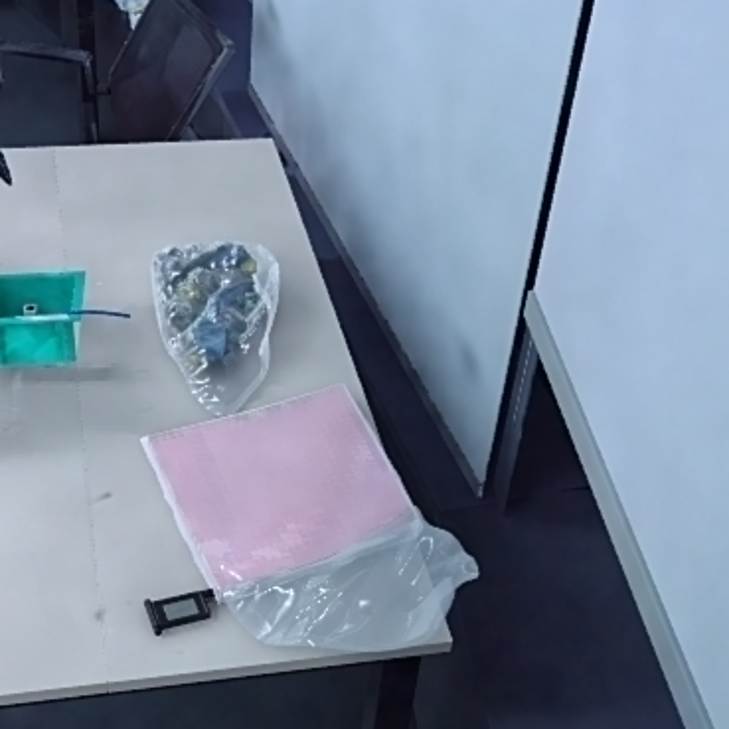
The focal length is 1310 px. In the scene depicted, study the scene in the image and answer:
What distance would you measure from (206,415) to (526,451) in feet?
2.21

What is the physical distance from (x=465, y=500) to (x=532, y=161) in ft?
1.99

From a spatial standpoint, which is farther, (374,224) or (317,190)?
(317,190)

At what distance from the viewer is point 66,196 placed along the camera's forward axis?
222.2 centimetres

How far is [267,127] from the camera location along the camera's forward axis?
3.08 meters

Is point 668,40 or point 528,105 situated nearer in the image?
point 668,40

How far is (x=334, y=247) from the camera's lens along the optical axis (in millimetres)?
2706

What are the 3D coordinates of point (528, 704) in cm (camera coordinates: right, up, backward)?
(23.0, -47.7, -184.3)

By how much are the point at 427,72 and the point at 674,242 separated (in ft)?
2.86

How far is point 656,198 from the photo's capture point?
1404mm

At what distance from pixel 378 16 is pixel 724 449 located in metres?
1.30

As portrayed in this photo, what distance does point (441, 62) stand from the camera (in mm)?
2070

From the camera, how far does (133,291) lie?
2.03 metres

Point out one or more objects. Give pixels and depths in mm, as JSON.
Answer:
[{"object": "green bin", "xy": [0, 303], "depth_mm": 1801}]

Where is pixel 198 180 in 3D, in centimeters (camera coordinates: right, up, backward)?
(-29.1, 32.2, -230.0)

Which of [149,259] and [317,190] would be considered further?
[317,190]

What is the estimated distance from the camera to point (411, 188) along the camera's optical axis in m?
2.26

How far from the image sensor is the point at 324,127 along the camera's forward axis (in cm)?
268.0
